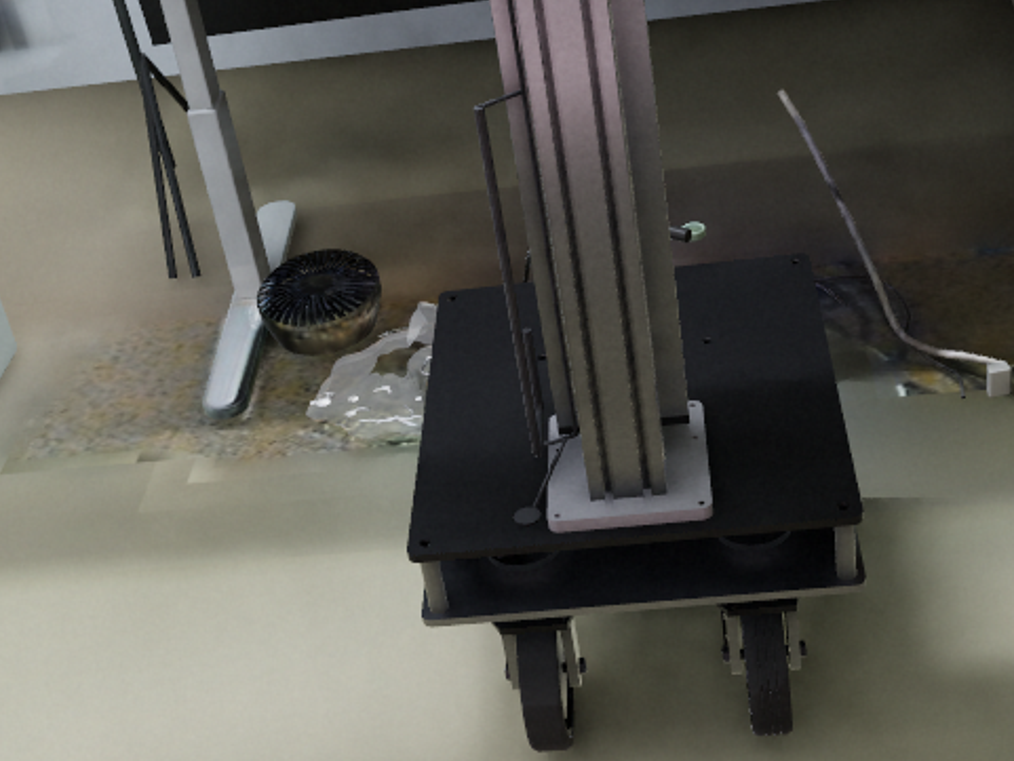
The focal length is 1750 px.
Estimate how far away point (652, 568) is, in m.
1.871
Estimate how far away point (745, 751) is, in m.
2.013
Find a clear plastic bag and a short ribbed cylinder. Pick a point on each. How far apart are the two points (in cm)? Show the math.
Clear plastic bag: pixel (372, 395), depth ~ 265.7 cm
Short ribbed cylinder: pixel (348, 317), depth ~ 282.2 cm
Difference across the image ~ 13.2 cm
Depth difference = 282.2 - 265.7 = 16.5 cm
Distance = sqrt(difference across the image**2 + depth difference**2) = sqrt(13.2**2 + 16.5**2) = 21.1 cm
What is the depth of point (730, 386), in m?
1.968
